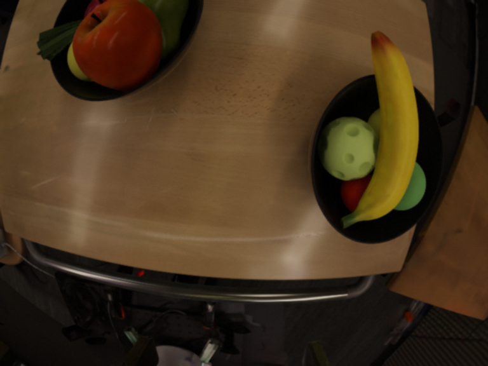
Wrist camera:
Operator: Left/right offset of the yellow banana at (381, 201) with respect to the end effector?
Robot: Right by 0.132 m
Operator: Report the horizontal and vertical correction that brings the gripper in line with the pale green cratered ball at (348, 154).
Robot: Right by 0.100 m / up by 0.113 m
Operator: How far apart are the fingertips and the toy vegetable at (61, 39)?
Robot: 0.297 m
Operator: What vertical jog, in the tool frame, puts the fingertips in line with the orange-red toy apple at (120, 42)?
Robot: Up by 0.187 m
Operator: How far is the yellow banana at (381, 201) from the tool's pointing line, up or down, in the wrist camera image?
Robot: Up by 0.071 m
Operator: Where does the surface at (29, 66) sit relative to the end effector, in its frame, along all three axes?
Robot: Left by 0.315 m / up by 0.261 m / forward by 0.108 m
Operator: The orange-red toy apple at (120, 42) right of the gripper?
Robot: No
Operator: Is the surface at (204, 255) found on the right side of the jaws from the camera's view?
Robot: No
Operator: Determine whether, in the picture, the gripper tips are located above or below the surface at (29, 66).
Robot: Below
